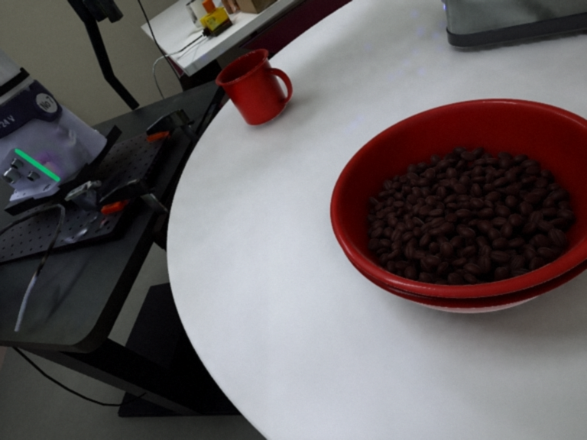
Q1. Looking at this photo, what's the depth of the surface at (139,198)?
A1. ~23.2 inches

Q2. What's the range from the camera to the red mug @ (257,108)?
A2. ~20.2 inches

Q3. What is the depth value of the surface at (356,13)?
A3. ~26.7 inches

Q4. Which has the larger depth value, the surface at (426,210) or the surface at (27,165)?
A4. the surface at (27,165)

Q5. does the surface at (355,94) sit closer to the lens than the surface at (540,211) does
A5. no

